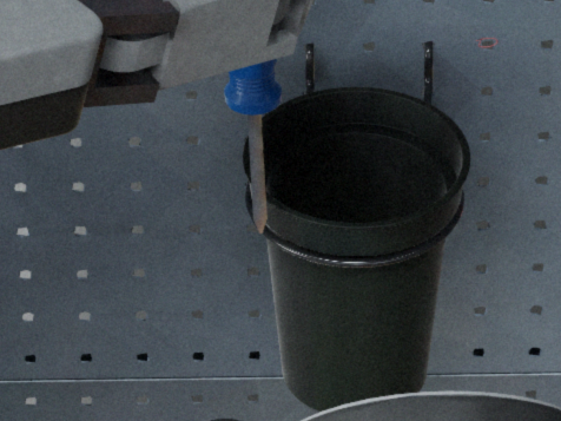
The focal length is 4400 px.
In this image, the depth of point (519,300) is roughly 6.4 feet.
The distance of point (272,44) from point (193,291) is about 1.2 feet.
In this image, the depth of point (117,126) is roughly 6.2 feet.
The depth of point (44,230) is 6.3 feet.
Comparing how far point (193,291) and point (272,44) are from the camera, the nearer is point (272,44).
